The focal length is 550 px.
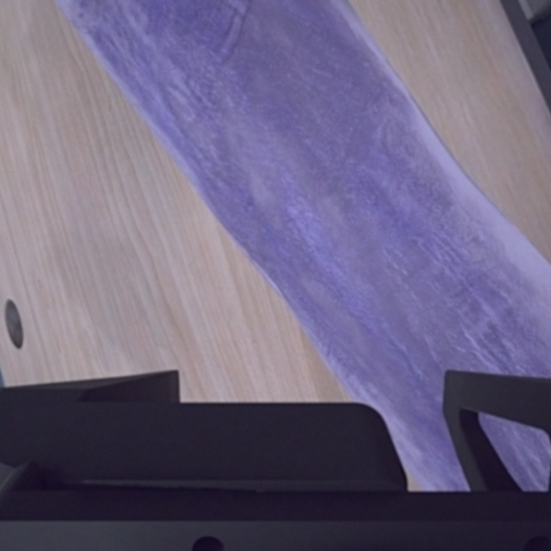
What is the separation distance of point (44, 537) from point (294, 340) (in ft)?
0.601

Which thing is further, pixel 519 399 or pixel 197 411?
pixel 519 399

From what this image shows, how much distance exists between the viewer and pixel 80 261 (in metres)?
0.399

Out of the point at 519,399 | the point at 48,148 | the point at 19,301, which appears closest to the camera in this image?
the point at 519,399

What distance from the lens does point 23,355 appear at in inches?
21.01

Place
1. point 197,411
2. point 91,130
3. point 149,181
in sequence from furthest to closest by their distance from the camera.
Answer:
point 91,130, point 149,181, point 197,411

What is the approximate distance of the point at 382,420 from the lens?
0.090m

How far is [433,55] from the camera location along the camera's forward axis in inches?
6.86

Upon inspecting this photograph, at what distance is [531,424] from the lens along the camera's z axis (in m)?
0.119

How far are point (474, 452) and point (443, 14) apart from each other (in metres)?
0.131

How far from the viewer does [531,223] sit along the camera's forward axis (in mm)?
162

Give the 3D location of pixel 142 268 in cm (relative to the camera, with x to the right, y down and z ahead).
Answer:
(-8.2, -0.4, 33.5)

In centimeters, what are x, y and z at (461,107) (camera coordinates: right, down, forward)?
(5.8, -5.3, 17.1)

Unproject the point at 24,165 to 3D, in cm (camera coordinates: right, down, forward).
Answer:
(-20.6, -9.0, 44.7)

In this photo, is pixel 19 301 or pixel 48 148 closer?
pixel 48 148

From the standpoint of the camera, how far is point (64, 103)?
0.373 metres

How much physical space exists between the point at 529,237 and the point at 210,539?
13.2cm

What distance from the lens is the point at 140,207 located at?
32.4 centimetres

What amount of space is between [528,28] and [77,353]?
37.9 cm

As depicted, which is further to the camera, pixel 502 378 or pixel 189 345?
pixel 189 345

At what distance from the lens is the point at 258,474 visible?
0.076m

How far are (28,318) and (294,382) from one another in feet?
1.126

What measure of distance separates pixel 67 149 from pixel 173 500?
359mm
